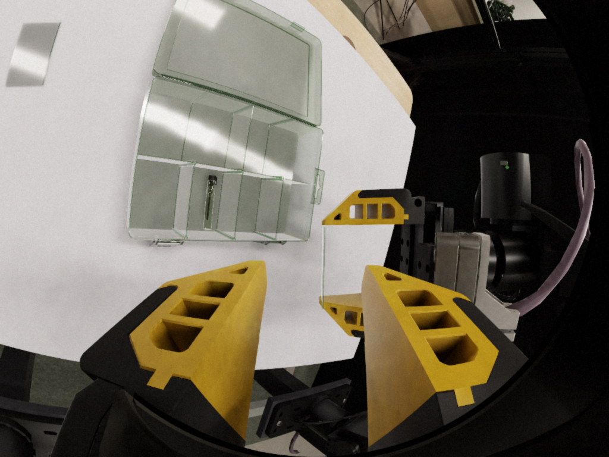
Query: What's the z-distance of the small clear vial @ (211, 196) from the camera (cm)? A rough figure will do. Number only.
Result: 25
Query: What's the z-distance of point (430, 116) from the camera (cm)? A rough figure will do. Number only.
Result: 122
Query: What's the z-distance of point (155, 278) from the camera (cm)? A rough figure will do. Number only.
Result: 23
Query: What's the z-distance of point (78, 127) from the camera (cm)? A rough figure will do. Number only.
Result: 16
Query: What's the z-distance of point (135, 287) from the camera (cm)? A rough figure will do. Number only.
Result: 22
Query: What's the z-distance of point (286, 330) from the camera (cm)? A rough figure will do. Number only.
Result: 37
